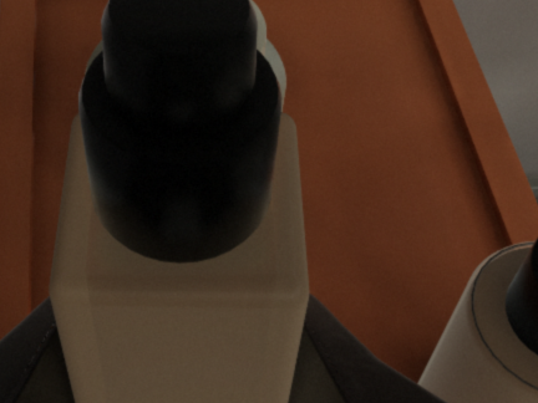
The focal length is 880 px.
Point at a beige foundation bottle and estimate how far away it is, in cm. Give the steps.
Pixel: (167, 268)
Endpoints: (51, 274), (307, 274)
Size in the image = 307 - 51 = 256 px
Physical size ~ 3.1 cm
Distance from the camera = focal length * physical size / size in the image = 880 * 3.1 / 256 = 10.7 cm
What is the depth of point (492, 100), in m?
0.287
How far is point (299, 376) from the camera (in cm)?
12.5
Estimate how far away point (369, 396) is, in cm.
9.5
